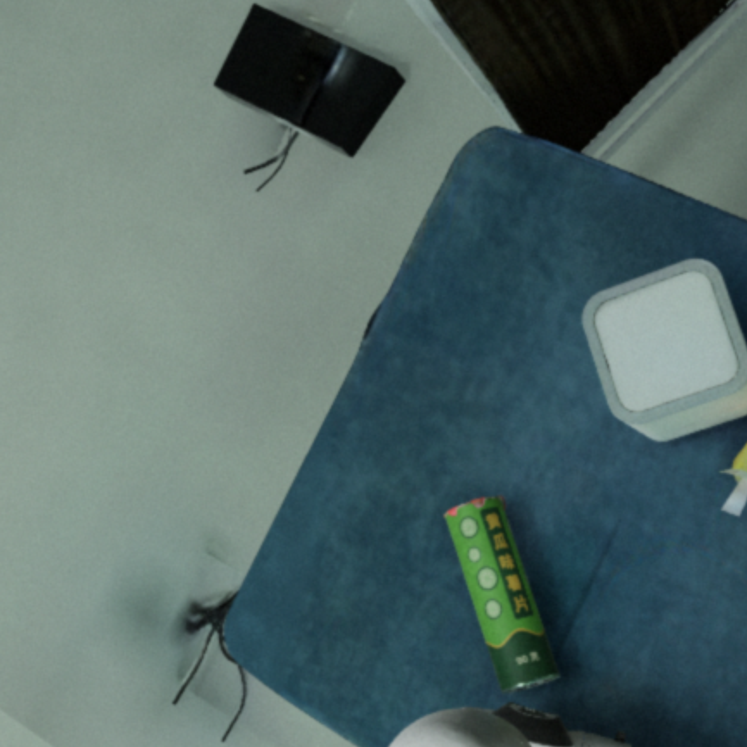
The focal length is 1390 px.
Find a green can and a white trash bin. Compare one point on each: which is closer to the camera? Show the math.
Green can: at (502, 577), depth ~ 148.8 cm
White trash bin: at (697, 373), depth ~ 133.9 cm
Comparison: 133.9 < 148.8
Closer to the camera: white trash bin
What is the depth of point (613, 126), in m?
2.07
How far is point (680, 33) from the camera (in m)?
2.02
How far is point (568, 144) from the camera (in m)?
2.02
